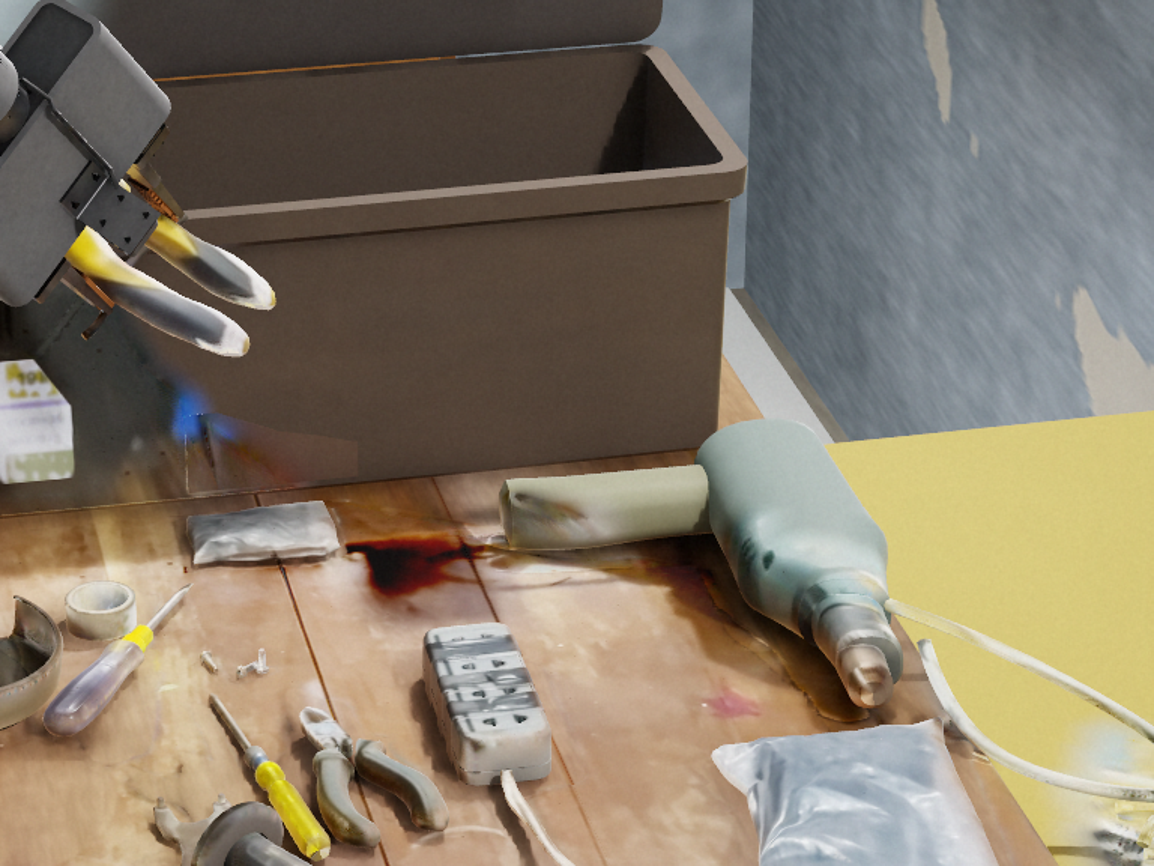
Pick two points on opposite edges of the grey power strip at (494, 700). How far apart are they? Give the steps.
Actual span ≈ 5.6 cm
Opposite edges: (437, 721), (534, 687)
Span in pixels = √((534 − 437)² + (721 − 687)²) = 103 px
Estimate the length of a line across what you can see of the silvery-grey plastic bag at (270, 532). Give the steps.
Actual span ≈ 8.6 cm
Opposite edges: (189, 540), (334, 527)
Span in pixels = √((334 − 189)² + (540 − 527)²) = 146 px
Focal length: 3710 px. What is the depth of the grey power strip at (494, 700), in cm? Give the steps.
Distance = focal length × actual span / span in pixels = 3710 × 5.6 / 103 = 201.7 cm
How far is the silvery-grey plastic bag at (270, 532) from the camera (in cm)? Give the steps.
Distance = focal length × actual span / span in pixels = 3710 × 8.6 / 146 = 218.5 cm
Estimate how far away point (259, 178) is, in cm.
236.8
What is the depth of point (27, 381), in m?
2.176
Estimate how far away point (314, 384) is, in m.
2.220
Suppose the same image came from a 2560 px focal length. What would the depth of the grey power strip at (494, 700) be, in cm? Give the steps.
Distance = focal length × actual span / span in pixels = 2560 × 5.6 / 103 = 139.2 cm
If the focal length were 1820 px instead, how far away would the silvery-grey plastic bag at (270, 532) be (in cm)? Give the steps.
Distance = focal length × actual span / span in pixels = 1820 × 8.6 / 146 = 107.2 cm
